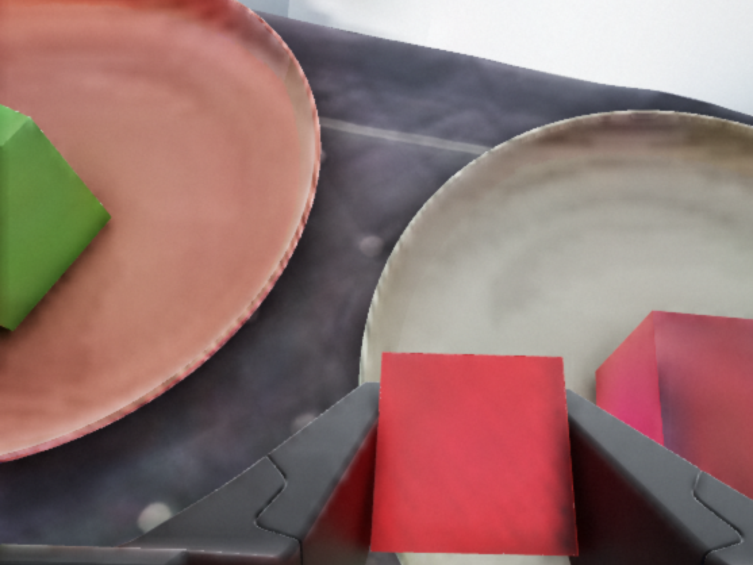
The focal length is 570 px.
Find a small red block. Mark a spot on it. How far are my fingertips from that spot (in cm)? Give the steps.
Where the fingertips would meet: pixel (454, 411), depth: about 10.8 cm
Small red block: pixel (460, 430), depth: about 8.9 cm
Ahead = object depth - fingertip depth = 8.9 - 10.8 = -1.9 cm
Right of the fingertips: about 0.0 cm
Down from the fingertips: about -0.1 cm
Distance = sqrt(ahead^2 + right^2 + down^2) = sqrt((-1.9)^2 + 0.0^2 + (-0.1)^2) = 1.9 cm
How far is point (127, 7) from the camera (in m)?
0.24
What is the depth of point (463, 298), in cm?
19.5
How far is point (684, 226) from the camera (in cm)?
21.2
